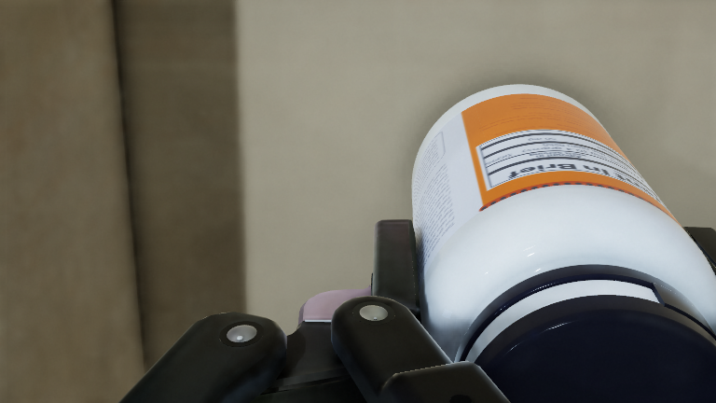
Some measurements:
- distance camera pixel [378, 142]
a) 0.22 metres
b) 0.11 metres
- a)
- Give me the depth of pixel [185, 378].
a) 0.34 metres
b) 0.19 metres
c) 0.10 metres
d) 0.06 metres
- c)
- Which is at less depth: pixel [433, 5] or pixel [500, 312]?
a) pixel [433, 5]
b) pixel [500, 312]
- b)
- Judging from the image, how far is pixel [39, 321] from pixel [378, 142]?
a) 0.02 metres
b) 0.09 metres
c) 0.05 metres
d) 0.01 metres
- b)
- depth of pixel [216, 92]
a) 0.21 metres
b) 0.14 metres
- a)
